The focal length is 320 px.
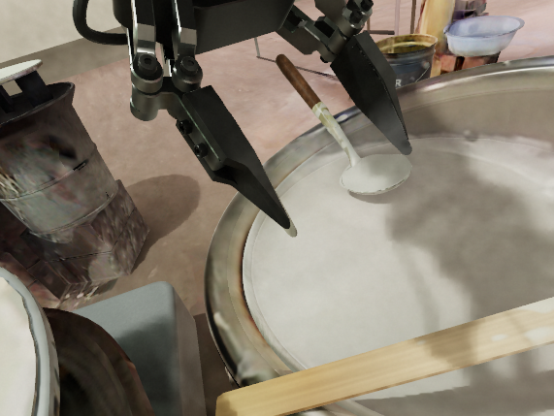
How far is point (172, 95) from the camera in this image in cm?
11.4

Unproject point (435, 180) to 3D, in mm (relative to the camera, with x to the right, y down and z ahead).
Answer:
(219, -36, 457)

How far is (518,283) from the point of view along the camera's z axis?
1.021ft

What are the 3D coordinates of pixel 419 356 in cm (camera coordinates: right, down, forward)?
(9.0, 9.5, 20.1)

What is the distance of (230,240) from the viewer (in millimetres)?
399

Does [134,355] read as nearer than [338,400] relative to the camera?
No

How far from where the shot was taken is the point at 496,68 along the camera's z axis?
18.12 inches

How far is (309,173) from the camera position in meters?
0.526

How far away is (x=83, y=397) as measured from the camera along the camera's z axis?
0.202 m

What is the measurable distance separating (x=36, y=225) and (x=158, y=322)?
2.286 ft

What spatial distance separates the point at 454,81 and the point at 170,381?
0.777 m

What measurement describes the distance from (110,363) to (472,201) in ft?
1.393

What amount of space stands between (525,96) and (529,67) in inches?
1.37

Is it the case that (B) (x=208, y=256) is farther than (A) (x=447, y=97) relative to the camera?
No

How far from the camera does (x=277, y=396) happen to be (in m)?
0.214

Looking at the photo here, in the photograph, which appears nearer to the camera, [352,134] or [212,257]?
[212,257]

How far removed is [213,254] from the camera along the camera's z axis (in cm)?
37.9
